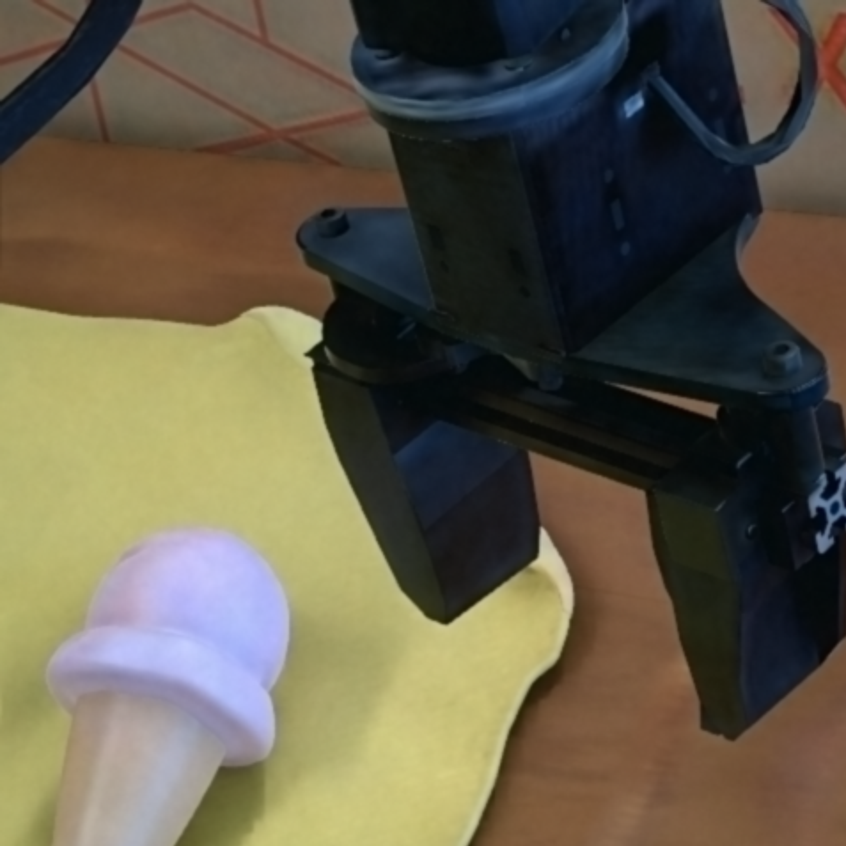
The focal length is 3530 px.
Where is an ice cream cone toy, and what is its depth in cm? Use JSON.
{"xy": [144, 749], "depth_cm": 60.9}
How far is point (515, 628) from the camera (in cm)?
64.3
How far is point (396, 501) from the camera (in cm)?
55.1
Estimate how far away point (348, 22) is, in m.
0.741
